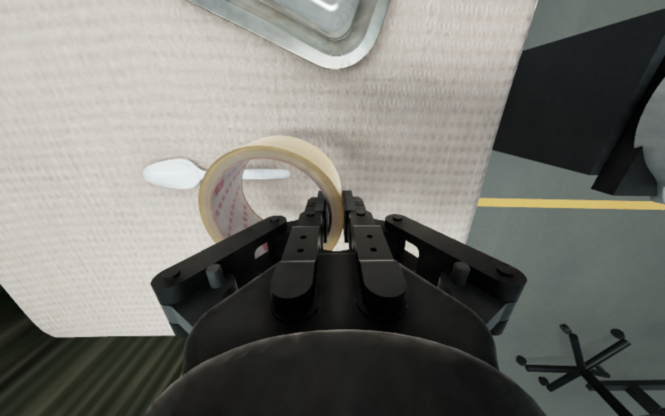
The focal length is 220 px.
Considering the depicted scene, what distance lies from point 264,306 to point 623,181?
343 millimetres

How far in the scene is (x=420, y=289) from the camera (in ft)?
0.226

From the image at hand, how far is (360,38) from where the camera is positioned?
166 millimetres

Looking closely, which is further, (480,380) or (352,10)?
(352,10)

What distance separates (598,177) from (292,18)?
0.341m

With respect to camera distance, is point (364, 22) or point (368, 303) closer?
point (368, 303)

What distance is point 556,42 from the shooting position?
0.265 metres

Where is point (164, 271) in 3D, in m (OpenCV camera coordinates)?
(-0.060, 0.023, 0.077)

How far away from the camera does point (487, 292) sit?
74 millimetres

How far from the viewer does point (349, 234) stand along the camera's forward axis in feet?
0.392

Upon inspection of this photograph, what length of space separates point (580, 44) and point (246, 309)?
408 mm

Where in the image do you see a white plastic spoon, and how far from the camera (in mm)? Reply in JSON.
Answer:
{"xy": [171, 169], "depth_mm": 218}

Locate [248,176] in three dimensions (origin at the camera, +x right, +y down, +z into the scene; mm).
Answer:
(-85, -32, 218)

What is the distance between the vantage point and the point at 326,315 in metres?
0.061

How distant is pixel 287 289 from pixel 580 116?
1.181 ft

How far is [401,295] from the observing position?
57mm

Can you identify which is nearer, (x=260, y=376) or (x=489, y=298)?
(x=260, y=376)

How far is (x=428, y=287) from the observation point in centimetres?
7.0
